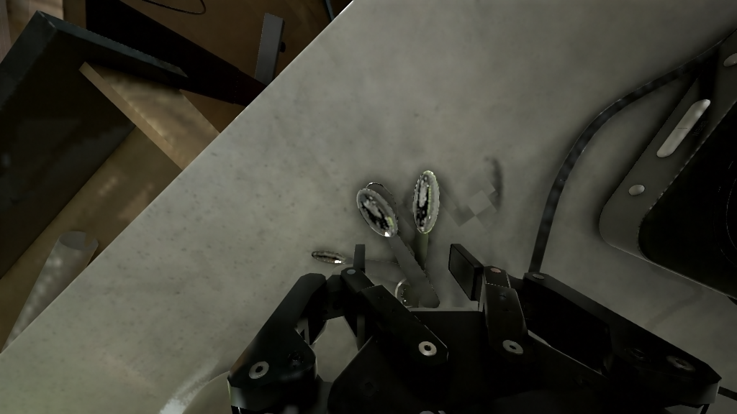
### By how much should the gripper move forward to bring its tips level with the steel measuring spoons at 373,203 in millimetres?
Around 22 mm.

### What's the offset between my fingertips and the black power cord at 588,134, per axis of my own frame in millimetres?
Right by 135 mm, up by 88 mm, forward by 14 mm.

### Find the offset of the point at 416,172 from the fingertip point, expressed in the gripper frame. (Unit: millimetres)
Right by 11 mm, up by 59 mm, forward by 26 mm.

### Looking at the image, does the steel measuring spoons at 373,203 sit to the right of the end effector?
Nope.

